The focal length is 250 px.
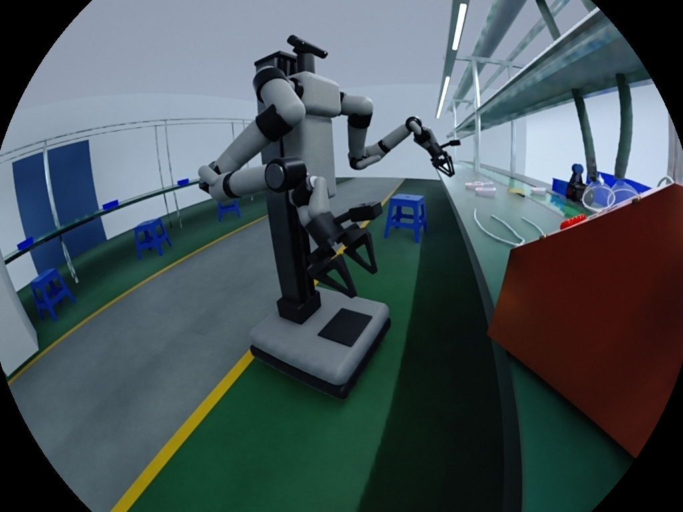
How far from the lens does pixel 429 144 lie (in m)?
0.858

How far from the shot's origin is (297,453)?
639 millimetres

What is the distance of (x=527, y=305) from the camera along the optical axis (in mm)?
137

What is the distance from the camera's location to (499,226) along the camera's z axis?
46.3 centimetres

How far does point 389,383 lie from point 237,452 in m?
0.659

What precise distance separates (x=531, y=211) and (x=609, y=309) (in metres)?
0.695

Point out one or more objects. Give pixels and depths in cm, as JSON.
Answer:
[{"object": "stool", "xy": [407, 201], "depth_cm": 224.2}]

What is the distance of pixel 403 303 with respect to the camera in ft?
4.708

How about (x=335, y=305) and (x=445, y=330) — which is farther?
(x=445, y=330)

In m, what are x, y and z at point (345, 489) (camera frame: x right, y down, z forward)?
(0.013, 0.714, 0.515)

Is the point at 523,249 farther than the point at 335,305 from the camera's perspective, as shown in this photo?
No

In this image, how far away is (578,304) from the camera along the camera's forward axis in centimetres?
9.8

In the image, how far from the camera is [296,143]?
65.7 cm

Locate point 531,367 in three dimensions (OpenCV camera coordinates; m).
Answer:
(0.143, 0.084, 0.133)

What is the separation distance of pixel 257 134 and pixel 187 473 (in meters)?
1.099

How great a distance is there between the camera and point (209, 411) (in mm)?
763

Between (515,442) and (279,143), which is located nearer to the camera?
(515,442)

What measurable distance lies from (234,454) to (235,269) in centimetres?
157.4
